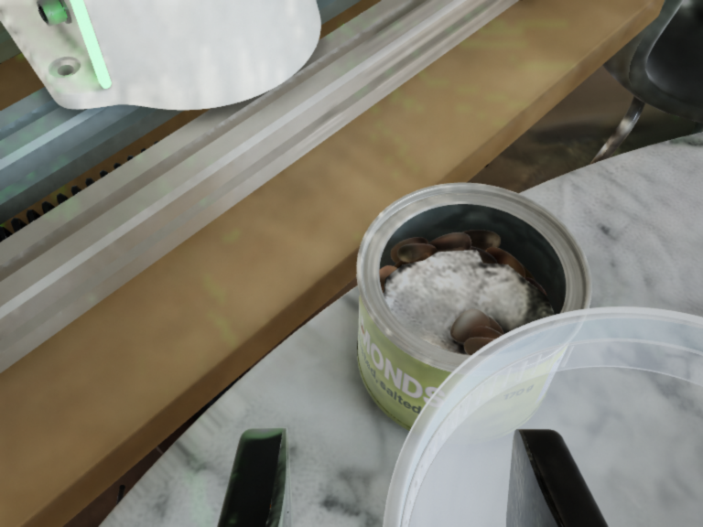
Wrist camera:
the brown nut at 416,250 camera distance = 30 centimeters.
the surface at 372,403 z distance from camera = 31 centimeters.
the surface at 442,98 z distance from camera = 47 centimeters.
real distance the surface at 693,300 to the brown nut at 416,250 = 14 centimeters.
the surface at 442,98–the surface at 221,263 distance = 18 centimeters.
